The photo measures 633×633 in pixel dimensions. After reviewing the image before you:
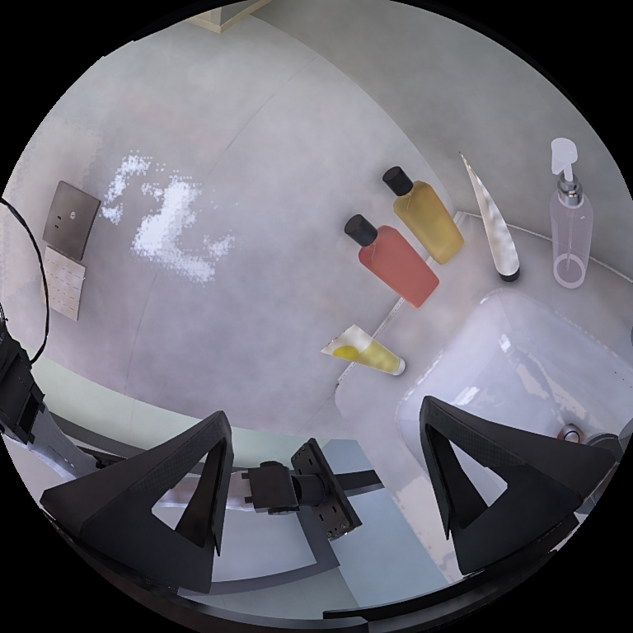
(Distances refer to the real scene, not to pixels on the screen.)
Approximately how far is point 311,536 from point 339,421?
1.039 meters

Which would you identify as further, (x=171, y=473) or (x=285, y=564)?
(x=285, y=564)

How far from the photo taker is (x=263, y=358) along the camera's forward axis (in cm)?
38.0

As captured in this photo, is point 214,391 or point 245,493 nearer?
point 245,493

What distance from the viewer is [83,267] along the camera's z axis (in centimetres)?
19.5

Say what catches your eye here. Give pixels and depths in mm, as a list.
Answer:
- salmon-red bottle (386, 250): 298 mm
- yellow bottle (441, 243): 337 mm
- yellow white container (366, 345): 303 mm
- clear pump bottle (563, 230): 126 mm

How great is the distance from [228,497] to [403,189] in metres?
0.497

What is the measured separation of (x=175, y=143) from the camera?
18.6cm

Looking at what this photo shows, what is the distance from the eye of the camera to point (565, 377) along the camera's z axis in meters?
0.211

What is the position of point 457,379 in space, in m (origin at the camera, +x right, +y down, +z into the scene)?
(0.245, 0.109, 0.341)

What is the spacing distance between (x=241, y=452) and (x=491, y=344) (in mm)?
1237

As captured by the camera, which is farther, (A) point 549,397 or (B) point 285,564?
(B) point 285,564

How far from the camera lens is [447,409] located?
7.2 cm

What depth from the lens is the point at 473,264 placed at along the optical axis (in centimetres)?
32.4

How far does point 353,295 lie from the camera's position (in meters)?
0.384

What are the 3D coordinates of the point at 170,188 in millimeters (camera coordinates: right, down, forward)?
(-177, -155, 212)

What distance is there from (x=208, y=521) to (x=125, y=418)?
3.601 ft

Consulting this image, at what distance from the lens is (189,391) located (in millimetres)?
356
